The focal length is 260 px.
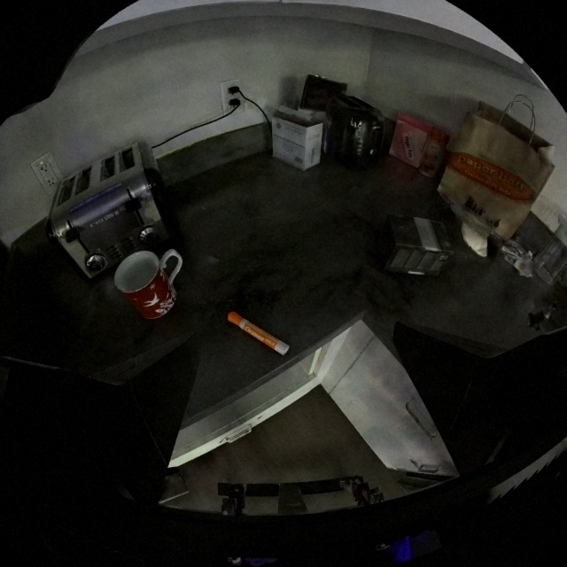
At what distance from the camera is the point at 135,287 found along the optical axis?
458 mm

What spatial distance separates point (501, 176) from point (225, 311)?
0.70 m

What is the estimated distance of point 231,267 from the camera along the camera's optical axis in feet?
1.70

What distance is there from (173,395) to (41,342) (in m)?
0.62

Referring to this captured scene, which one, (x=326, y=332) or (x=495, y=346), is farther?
(x=326, y=332)

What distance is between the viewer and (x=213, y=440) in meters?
0.75

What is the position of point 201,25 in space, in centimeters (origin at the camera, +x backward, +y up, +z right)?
(-40.1, 64.6, -20.5)

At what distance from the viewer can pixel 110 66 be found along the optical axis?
36.2 cm

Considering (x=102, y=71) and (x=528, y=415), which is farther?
(x=102, y=71)

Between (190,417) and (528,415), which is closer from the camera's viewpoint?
(528,415)

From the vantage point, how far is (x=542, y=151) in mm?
330

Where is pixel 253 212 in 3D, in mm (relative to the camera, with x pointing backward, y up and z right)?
(-616, 173, -72)

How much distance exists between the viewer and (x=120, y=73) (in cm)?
39.1

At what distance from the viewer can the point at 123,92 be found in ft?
1.43

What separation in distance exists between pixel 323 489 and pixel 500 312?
36.92 inches

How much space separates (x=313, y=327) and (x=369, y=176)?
52.9 centimetres

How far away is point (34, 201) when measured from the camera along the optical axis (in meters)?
0.46
